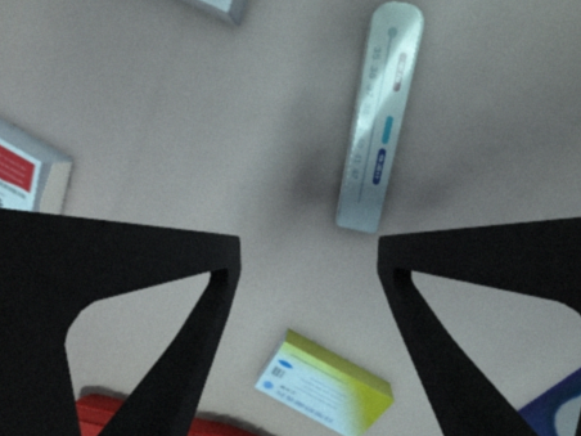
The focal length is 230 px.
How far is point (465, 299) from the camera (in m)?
0.176
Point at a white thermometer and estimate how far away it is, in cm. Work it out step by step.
Position in the image: (370, 163)
Edge pixels: (354, 110), (402, 121)
Size in pixels = √((402 − 354)² + (121 − 110)²) = 49 px
Actual size ≈ 3.0 cm
Distance from the camera = focal length × actual size ÷ size in pixels = 230 × 3.0 ÷ 49 = 14.1 cm
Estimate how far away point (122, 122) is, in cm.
17.5
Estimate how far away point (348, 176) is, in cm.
15.4
